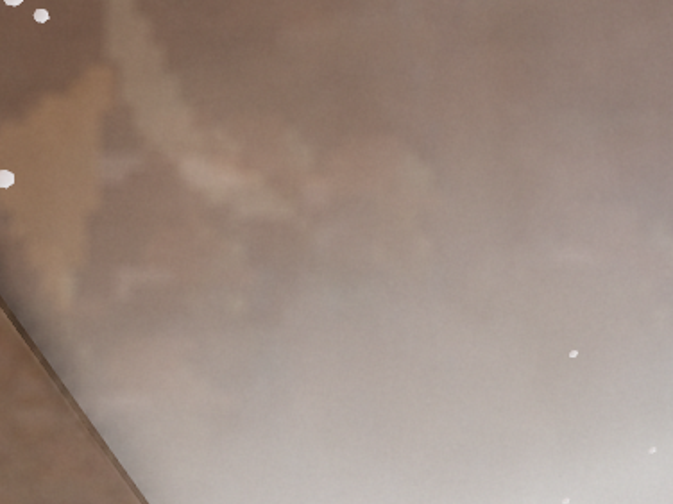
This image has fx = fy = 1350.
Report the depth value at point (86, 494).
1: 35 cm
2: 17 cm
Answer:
2: 17 cm
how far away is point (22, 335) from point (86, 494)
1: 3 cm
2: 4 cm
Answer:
1: 3 cm
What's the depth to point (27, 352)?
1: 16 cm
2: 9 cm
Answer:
1: 16 cm
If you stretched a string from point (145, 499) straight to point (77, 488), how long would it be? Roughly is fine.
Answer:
1 cm.
